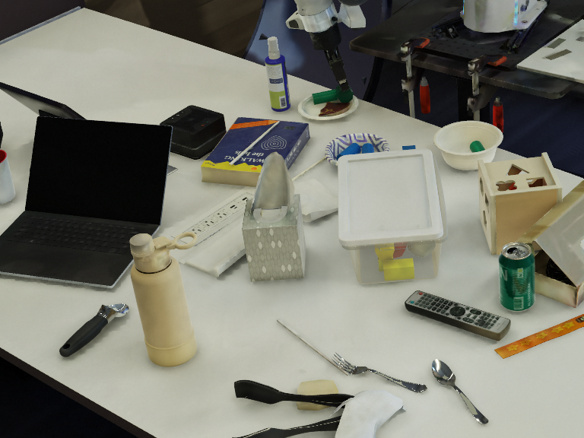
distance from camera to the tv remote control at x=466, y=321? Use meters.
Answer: 2.14
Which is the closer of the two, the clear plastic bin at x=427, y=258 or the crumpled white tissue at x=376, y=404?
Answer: crumpled white tissue
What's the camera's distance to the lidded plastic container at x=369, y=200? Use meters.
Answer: 2.35
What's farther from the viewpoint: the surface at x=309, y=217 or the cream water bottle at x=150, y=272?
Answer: surface at x=309, y=217
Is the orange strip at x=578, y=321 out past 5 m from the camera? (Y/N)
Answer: N
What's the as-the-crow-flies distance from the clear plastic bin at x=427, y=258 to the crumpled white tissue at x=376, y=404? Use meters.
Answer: 0.40
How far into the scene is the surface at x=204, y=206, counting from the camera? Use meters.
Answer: 2.63
